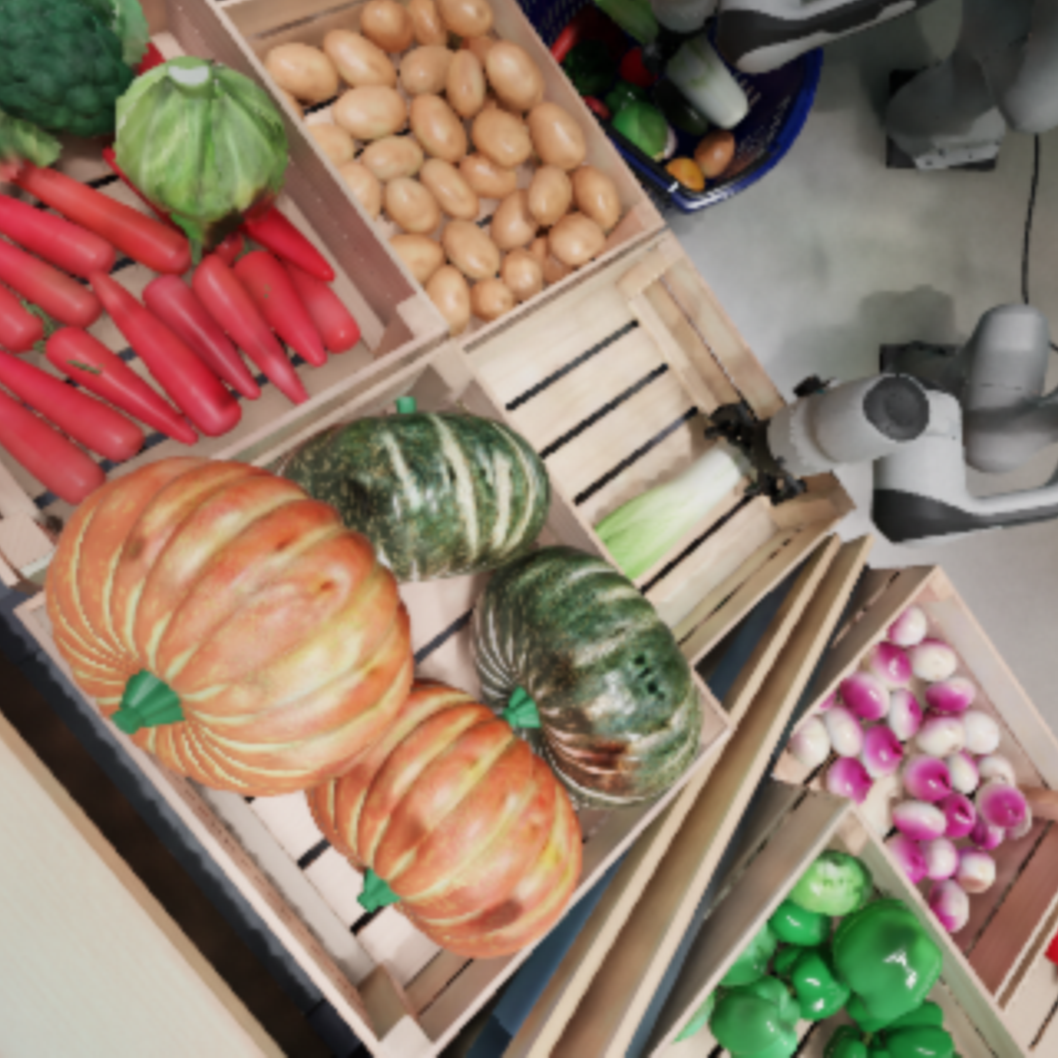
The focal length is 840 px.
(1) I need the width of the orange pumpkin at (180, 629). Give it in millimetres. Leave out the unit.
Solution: 218
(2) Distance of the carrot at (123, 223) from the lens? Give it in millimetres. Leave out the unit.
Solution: 713
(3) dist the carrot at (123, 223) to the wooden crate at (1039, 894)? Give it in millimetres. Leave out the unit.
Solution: 1313
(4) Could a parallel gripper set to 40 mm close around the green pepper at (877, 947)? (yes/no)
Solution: No
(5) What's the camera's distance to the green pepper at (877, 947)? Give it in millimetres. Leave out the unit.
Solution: 759
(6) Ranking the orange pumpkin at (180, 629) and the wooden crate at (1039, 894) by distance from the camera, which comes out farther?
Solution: wooden crate
